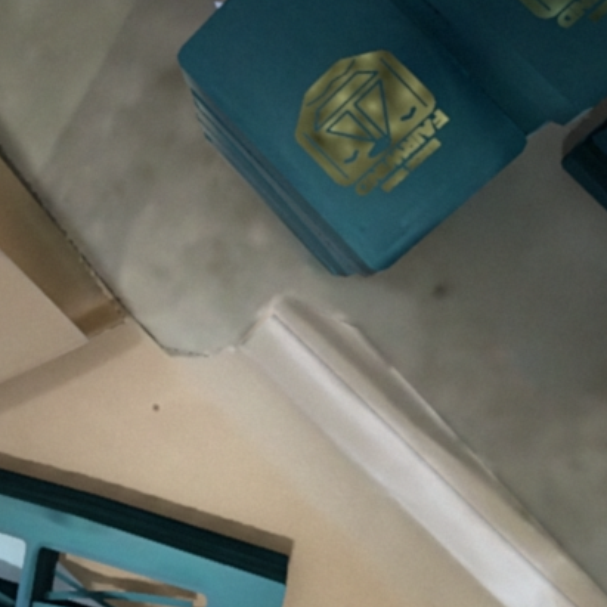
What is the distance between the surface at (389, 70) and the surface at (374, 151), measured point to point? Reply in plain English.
22 millimeters

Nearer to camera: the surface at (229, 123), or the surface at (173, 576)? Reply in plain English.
The surface at (229, 123), it seems.

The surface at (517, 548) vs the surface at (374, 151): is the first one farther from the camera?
yes

